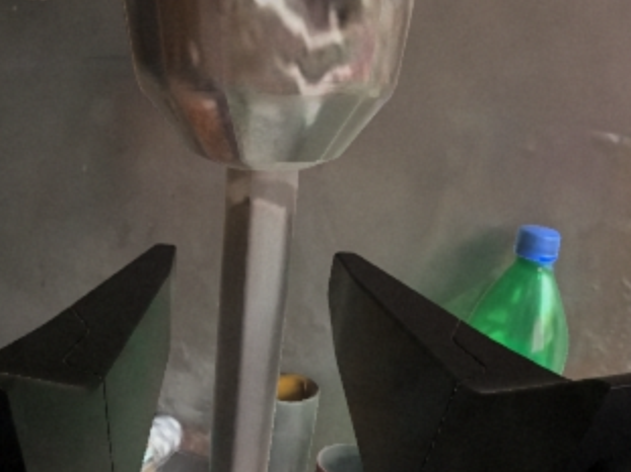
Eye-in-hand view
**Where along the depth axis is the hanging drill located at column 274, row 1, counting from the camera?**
7.2 cm.

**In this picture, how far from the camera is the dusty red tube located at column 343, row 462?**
40.7 cm.

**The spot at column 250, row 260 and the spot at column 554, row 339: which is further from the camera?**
The spot at column 554, row 339.

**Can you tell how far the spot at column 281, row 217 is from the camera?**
10.2 cm.

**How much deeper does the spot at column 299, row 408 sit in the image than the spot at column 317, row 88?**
34.2 cm.

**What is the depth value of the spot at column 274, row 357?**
11.1 cm.

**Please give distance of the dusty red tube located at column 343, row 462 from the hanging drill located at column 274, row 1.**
39.5 cm.

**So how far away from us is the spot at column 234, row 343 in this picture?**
10.8 cm.

